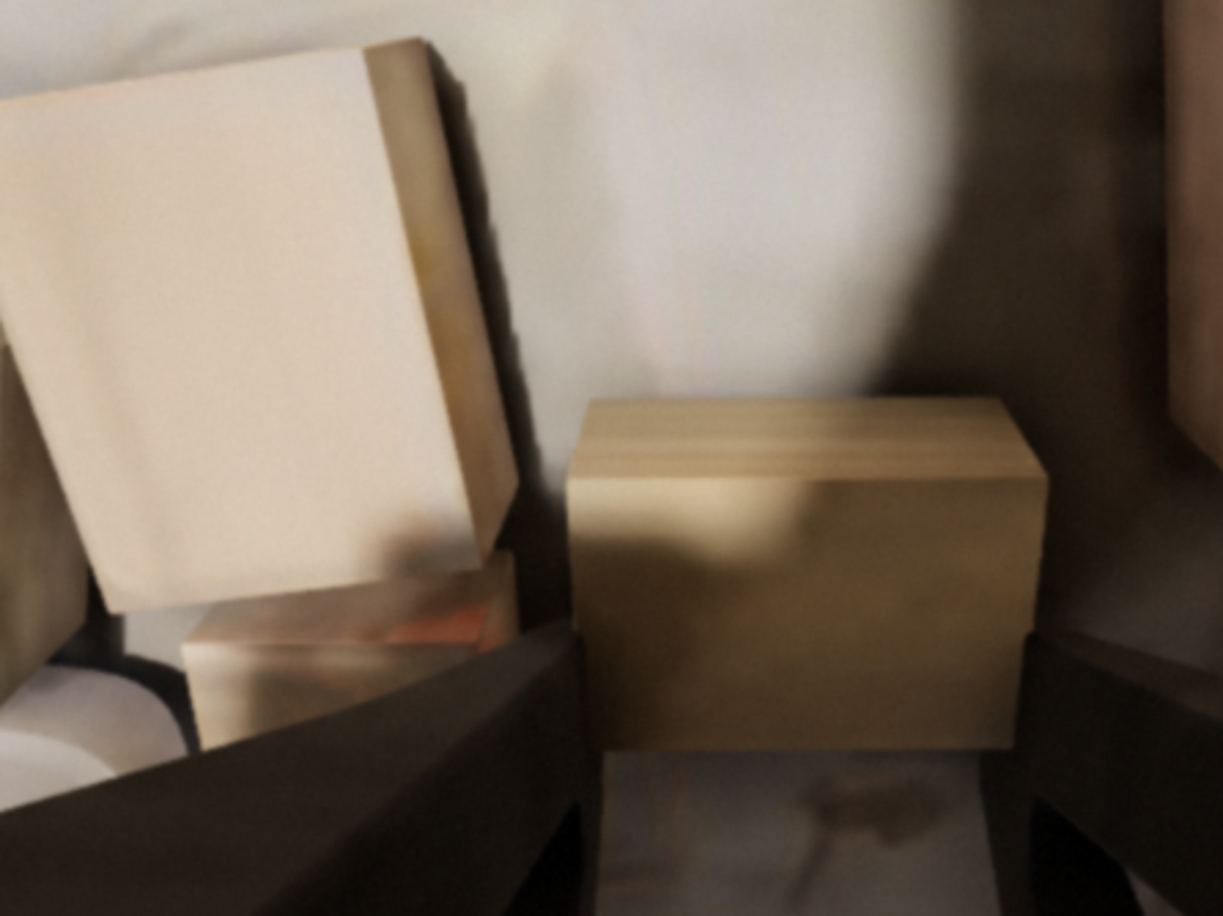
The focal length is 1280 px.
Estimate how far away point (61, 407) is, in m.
0.08
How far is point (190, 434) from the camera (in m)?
0.08
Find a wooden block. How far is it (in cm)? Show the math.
Location: (845, 563)
Edges: (571, 574), (1038, 574)
Span in the image = 1038 − 571 = 467 px
Physical span ≈ 3.0 cm
Distance from the camera = focal length × physical span / span in the image = 1280 × 3.0 / 467 = 8.2 cm
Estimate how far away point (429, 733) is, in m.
0.05
